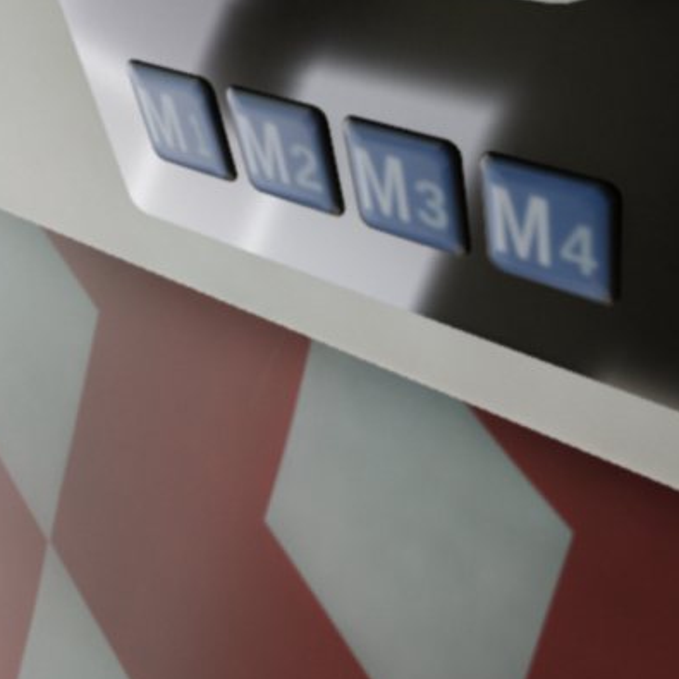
depth from camera for the surface at (399, 420)
(Unit: centimeters)
around 14 cm
For this image, determine the depth of the surface at (423, 550). (Unit: centimeters)
around 14 cm
Is it the surface at (624, 544) or the surface at (678, 141) that's farther from the camera?
the surface at (624, 544)
the depth at the surface at (497, 59) (centimeters)?
around 8 cm
Estimate, in the real 3D scene, the distance from the surface at (678, 141) to the surface at (397, 406). (Unit: centimeters)
around 7 cm
What is the range offset of the surface at (397, 406) behind the surface at (186, 119) (centimeters)?
around 3 cm
What is the distance between the surface at (624, 544) and the surface at (399, 420), measured point to point (centimeters)?
around 3 cm
how far away is the surface at (423, 550) from the surface at (186, 119)
(Unit: centimeters)
around 7 cm
